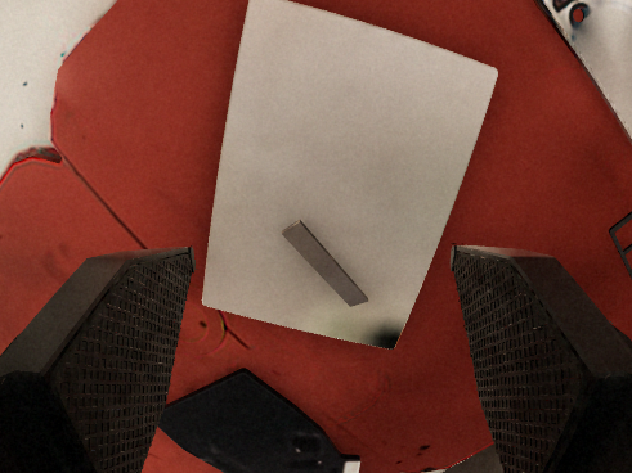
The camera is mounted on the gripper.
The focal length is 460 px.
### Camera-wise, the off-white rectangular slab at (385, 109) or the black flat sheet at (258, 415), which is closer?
The off-white rectangular slab.

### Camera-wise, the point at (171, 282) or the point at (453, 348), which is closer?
The point at (171, 282).

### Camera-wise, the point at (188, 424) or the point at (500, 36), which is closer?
The point at (500, 36).

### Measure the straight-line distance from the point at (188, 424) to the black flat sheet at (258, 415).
3cm.

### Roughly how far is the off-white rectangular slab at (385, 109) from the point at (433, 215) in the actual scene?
3cm.

